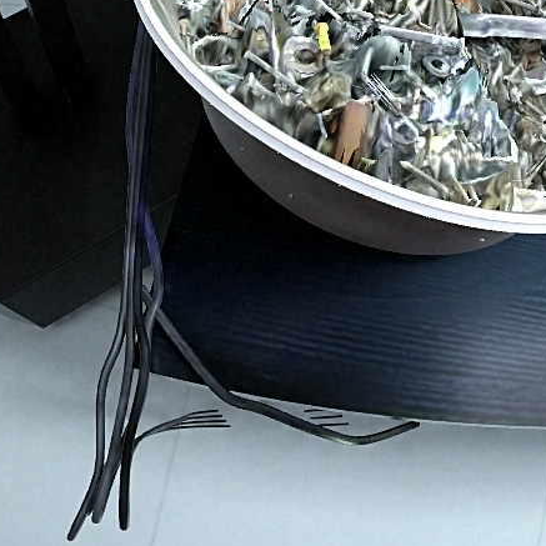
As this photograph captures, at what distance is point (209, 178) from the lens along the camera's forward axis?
0.241m

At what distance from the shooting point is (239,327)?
0.220m

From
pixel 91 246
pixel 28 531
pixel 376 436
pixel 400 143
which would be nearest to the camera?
pixel 400 143

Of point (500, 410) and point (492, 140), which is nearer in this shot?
point (492, 140)

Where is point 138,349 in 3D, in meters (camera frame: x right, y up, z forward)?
(-0.060, -0.035, 0.213)

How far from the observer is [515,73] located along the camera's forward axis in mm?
200

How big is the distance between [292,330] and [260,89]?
0.107 meters

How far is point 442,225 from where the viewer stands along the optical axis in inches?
6.70

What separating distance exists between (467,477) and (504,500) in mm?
108

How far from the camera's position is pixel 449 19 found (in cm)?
18.6

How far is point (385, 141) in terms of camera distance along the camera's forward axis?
0.550 ft

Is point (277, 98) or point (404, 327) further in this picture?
point (404, 327)

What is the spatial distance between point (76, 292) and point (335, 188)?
76.3 centimetres

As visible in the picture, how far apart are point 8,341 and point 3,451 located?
9.05 inches

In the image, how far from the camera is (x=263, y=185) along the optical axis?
8.53 inches

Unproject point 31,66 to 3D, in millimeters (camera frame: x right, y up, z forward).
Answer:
(-475, 392, 808)

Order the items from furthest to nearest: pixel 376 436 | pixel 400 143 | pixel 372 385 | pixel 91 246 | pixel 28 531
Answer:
pixel 28 531
pixel 91 246
pixel 376 436
pixel 372 385
pixel 400 143

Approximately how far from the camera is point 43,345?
90.4 centimetres

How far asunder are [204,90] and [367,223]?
3.38 inches

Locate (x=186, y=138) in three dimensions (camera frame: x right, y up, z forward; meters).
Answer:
(-0.145, 0.225, 0.785)

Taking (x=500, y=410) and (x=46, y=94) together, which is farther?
(x=46, y=94)

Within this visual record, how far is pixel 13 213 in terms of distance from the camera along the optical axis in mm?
718

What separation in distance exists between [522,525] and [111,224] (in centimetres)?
101.8
